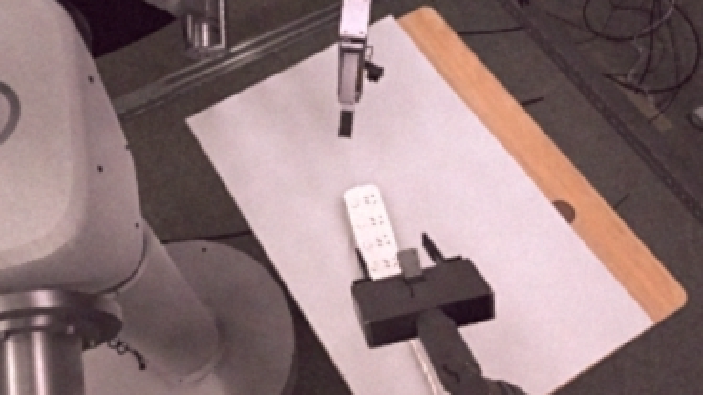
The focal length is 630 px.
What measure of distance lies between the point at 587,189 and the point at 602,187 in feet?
2.55

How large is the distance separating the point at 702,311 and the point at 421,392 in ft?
3.71

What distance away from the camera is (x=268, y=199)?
3.920 ft

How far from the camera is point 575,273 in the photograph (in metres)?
1.15

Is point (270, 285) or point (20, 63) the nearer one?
point (20, 63)

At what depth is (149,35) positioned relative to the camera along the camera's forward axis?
2170 millimetres

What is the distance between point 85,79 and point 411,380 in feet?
2.32

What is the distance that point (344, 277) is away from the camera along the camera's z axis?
3.714ft

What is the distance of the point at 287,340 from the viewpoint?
144.1cm

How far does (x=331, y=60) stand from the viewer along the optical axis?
133.7cm

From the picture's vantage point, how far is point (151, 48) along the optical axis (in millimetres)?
2145

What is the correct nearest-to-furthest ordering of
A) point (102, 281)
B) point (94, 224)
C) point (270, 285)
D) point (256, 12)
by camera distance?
point (94, 224)
point (102, 281)
point (270, 285)
point (256, 12)

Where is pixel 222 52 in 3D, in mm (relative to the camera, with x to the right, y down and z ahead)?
(-243, -271, 1174)

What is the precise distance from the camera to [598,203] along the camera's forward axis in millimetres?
1230

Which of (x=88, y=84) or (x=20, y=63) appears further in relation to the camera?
(x=88, y=84)

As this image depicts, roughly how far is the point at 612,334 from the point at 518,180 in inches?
12.61

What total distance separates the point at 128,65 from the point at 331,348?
144.9 centimetres

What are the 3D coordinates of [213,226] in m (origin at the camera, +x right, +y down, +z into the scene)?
(-0.418, 0.087, 1.865)

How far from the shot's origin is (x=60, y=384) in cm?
54.6

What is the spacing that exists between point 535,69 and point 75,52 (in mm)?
1777

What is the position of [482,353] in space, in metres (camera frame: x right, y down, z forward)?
(0.220, 0.266, 1.079)

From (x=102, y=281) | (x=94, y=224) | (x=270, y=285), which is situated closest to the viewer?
(x=94, y=224)

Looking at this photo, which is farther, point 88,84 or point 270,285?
point 270,285
